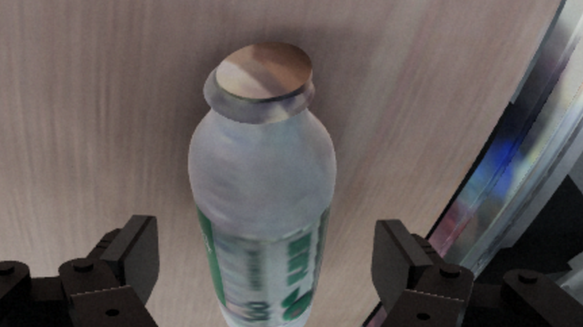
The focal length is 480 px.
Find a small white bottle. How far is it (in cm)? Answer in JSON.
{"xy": [257, 233], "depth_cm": 12.3}
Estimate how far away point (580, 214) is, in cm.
29.0
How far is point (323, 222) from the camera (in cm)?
13.5
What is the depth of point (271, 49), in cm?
12.2
